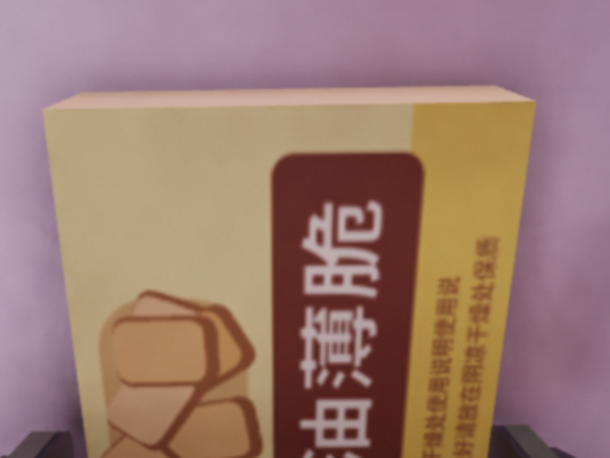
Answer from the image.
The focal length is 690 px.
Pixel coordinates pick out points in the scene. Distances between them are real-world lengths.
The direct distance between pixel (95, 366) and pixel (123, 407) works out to 0.4 in.
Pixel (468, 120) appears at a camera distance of 4.1 in.
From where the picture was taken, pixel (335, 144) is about 4.1 in away.
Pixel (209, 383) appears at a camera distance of 4.6 in.
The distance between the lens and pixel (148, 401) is 4.6 in.
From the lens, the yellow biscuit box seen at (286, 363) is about 4.5 in away.
